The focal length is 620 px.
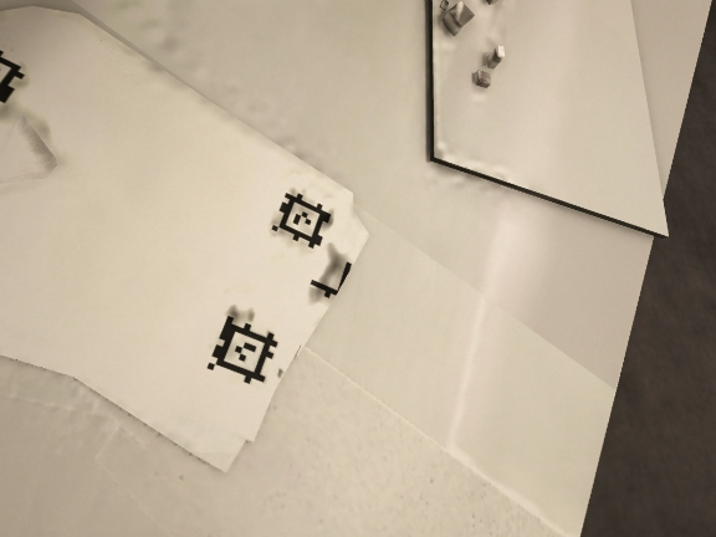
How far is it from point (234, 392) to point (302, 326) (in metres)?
0.069

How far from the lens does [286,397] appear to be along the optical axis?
1.445 feet

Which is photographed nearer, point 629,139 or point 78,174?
point 78,174

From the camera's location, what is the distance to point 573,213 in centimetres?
62.2

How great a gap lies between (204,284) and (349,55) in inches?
10.19

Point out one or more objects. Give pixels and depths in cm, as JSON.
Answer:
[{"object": "white paper sheet", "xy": [169, 211], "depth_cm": 44.7}, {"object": "small grey block", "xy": [458, 16], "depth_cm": 60.5}]

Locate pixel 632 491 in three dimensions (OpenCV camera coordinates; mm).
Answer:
(742, 605, 1629)

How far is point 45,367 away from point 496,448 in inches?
13.01

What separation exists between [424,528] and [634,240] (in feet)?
1.270

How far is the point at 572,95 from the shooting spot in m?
0.668

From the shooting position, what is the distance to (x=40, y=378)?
385 millimetres

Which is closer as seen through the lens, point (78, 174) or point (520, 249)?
point (78, 174)

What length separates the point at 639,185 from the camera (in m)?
0.668

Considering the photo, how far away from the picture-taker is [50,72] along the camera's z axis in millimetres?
445

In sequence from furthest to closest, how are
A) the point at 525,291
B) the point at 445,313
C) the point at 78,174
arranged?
the point at 525,291 → the point at 445,313 → the point at 78,174

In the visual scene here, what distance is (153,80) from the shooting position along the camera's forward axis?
47.5cm

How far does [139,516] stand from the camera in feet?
1.252

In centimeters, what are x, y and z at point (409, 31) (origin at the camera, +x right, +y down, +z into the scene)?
(5.1, -23.2, 60.6)
